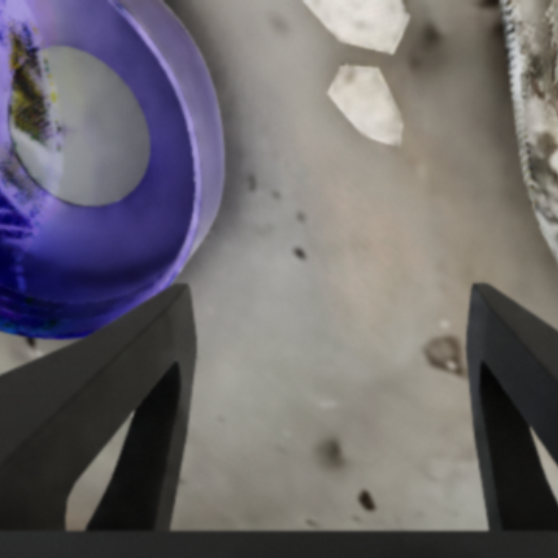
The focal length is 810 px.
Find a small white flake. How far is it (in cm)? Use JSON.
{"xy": [378, 104], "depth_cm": 21.2}
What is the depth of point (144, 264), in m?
0.24
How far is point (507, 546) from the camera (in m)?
0.06
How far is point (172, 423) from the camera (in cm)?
12.9
